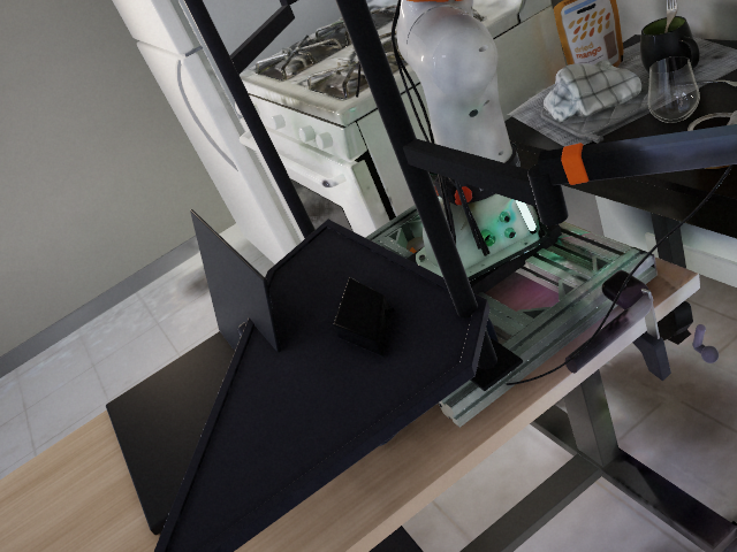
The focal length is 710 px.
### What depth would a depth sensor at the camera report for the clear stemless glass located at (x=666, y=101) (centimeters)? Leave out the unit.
132.9

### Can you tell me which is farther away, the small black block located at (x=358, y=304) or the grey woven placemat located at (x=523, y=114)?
grey woven placemat

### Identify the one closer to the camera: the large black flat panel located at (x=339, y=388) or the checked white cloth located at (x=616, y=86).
large black flat panel

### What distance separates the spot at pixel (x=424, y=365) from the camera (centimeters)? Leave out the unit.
88.2

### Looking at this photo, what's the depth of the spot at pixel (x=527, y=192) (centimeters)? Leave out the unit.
63.4

